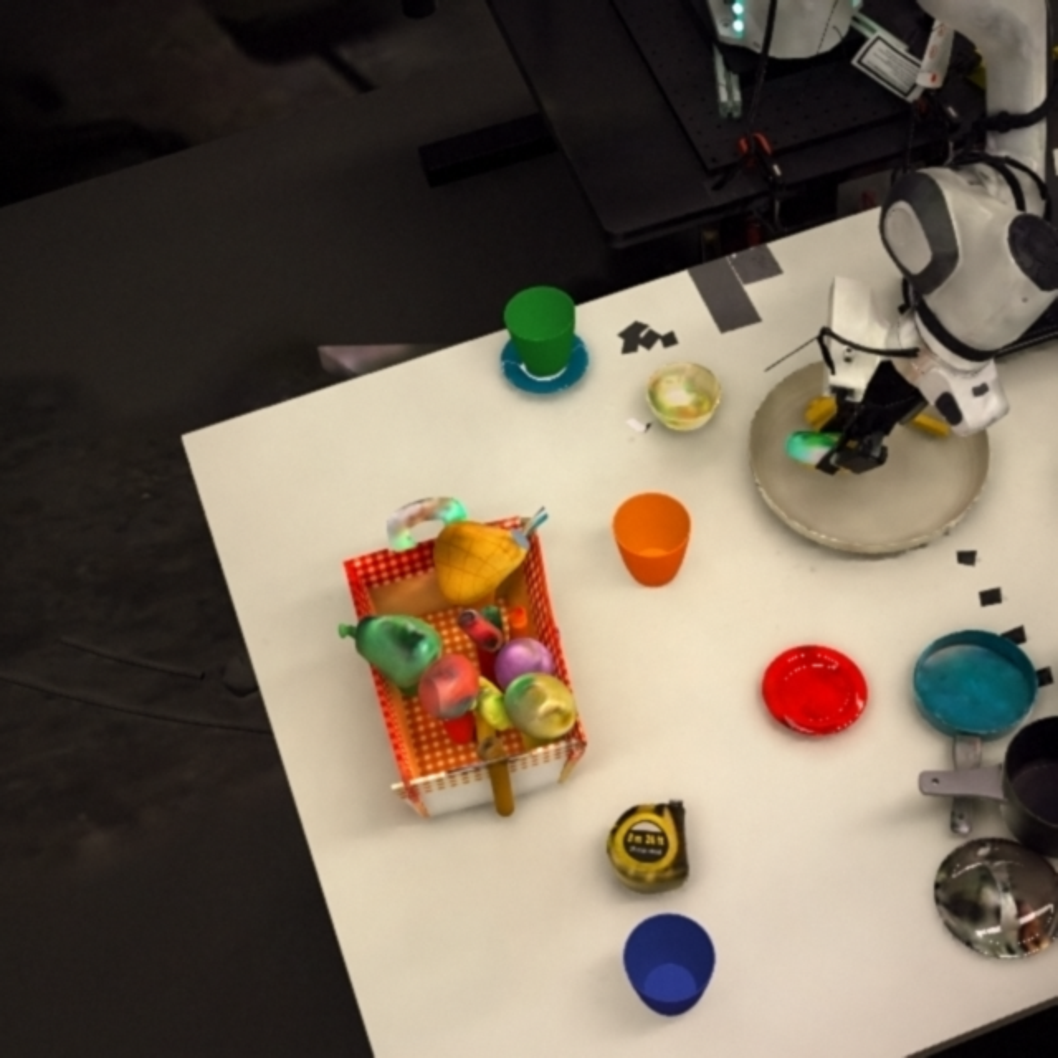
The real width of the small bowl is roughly 0.08 meters.
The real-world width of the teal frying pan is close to 0.12 meters.
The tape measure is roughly 0.07 meters across.
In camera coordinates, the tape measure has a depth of 1.53 meters.
